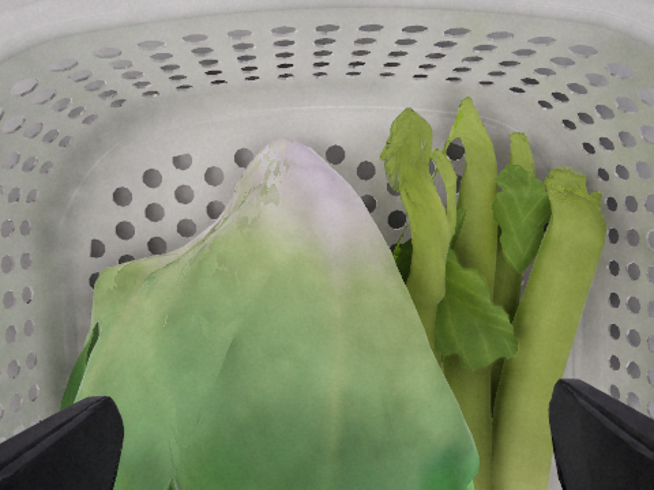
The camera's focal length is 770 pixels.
1. How far is the point at (x=27, y=464) from me, looking through this camera?
Approximately 4.3 inches.
2. Tell me the depth offset from the point at (x=243, y=387) to the point at (x=243, y=206).
The point at (x=243, y=206) sits 1.5 inches further back.
3. Find the distance between the point at (x=187, y=136) and the point at (x=187, y=223).
Somewhere around 1.2 inches.
4. how about the point at (x=40, y=381), is it farther than 30 inches from the camera
Return a boolean.
False
5. What's the depth to the point at (x=187, y=136)?
Somewhere near 10.5 inches.
6. Estimate depth: the point at (x=187, y=223).
It's 10.9 inches away.
